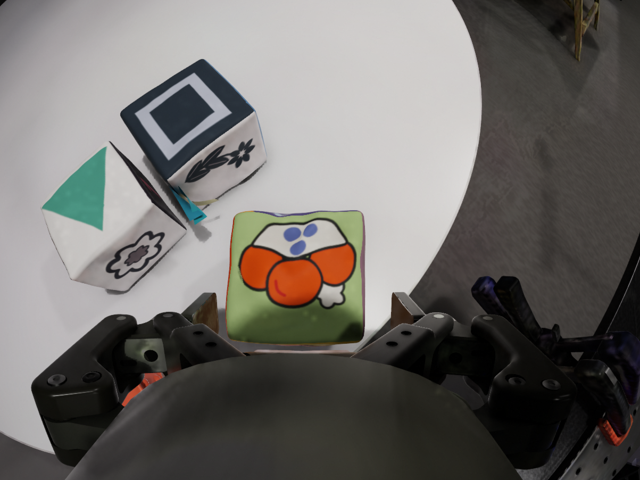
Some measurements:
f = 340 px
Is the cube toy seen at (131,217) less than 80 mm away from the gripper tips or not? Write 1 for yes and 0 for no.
0
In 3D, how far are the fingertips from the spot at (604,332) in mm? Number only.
259
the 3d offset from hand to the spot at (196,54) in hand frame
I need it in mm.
left: 123, up: 218 and forward: 179
